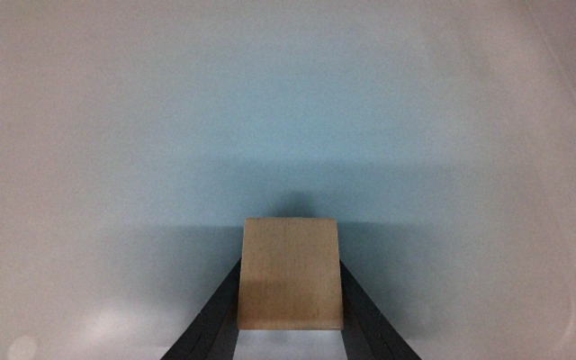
the wooden cube near x=298, y=266 camera distance	8.3 cm
the spot at x=569, y=110 camera distance	14.8 cm
the spot at x=37, y=314 camera distance	11.8 cm
the spot at x=478, y=58 camera distance	17.7 cm
the spot at x=98, y=311 camera distance	11.9 cm
the spot at x=333, y=133 camera distance	15.4 cm
the spot at x=18, y=153 depth (from camera)	14.3 cm
